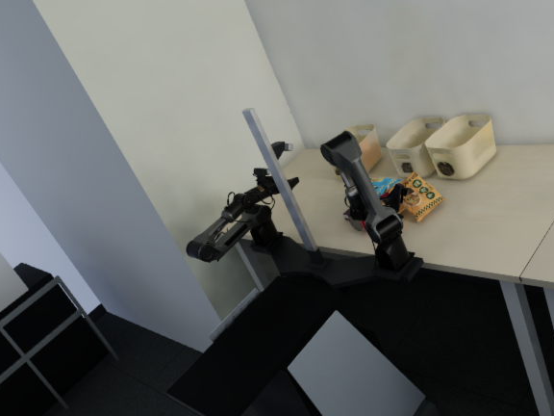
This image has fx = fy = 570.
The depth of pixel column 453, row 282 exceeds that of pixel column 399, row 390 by 0.76 m.
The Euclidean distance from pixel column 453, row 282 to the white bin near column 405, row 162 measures 0.87 m.
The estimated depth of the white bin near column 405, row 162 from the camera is 2.21 m.
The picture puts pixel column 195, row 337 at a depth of 3.05 m.
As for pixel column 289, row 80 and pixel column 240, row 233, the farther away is pixel column 289, row 80.
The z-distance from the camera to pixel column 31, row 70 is 2.33 m.
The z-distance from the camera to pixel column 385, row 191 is 2.07 m.
